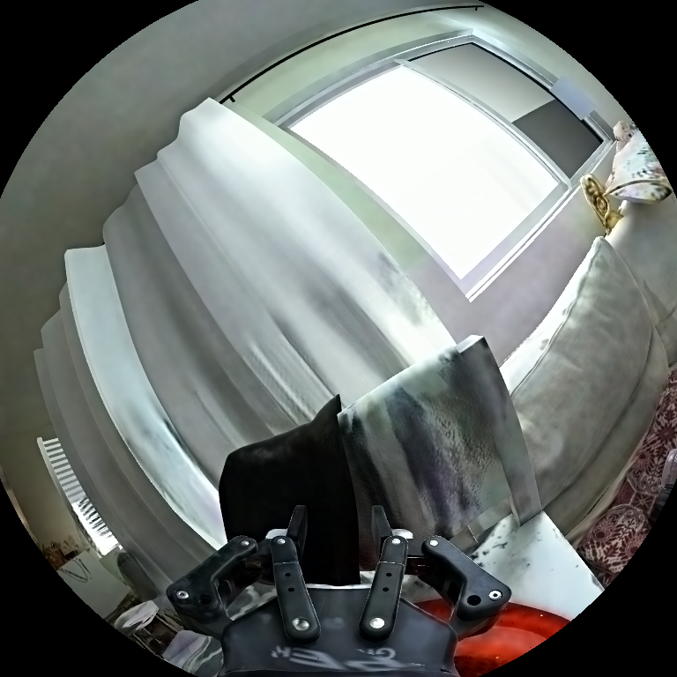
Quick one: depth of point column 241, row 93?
~73.3 centimeters
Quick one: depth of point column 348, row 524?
~13.9 centimeters
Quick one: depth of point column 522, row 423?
~30.0 centimeters
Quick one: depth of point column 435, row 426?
~16.9 centimeters
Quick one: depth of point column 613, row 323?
~24.8 centimeters
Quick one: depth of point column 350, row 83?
~72.9 centimeters
